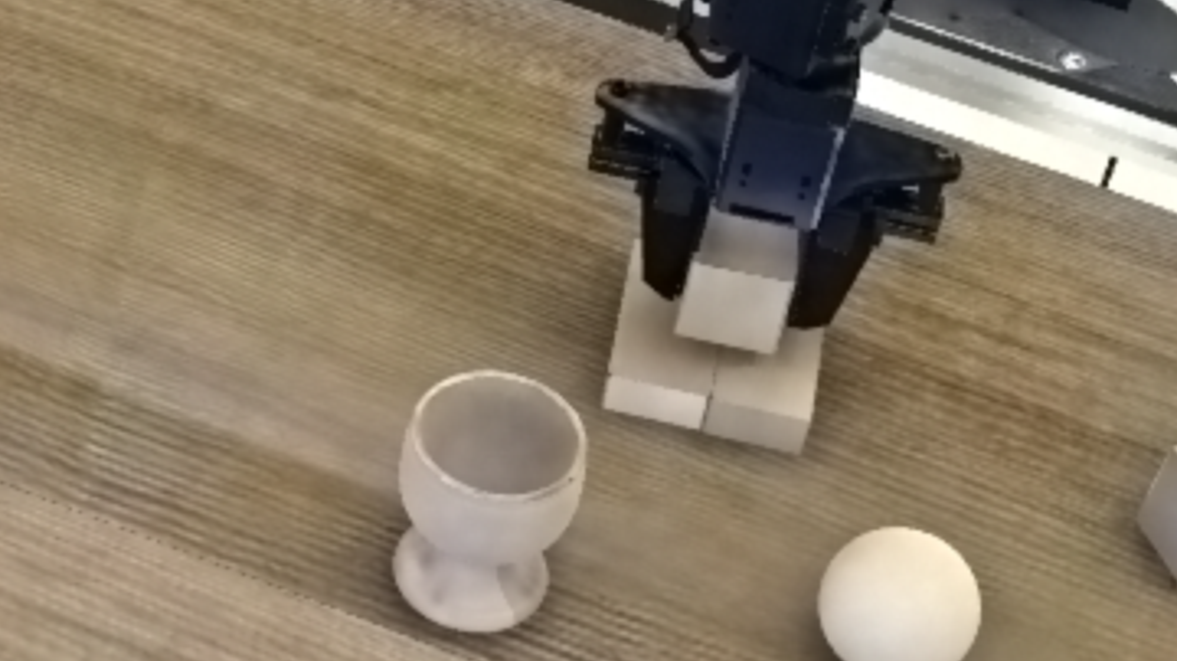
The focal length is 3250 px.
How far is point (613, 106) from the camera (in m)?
0.908
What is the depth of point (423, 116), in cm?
104.4
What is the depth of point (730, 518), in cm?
92.6
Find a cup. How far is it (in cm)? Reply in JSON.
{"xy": [462, 446], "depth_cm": 88.9}
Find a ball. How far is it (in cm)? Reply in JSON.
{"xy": [897, 610], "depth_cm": 85.8}
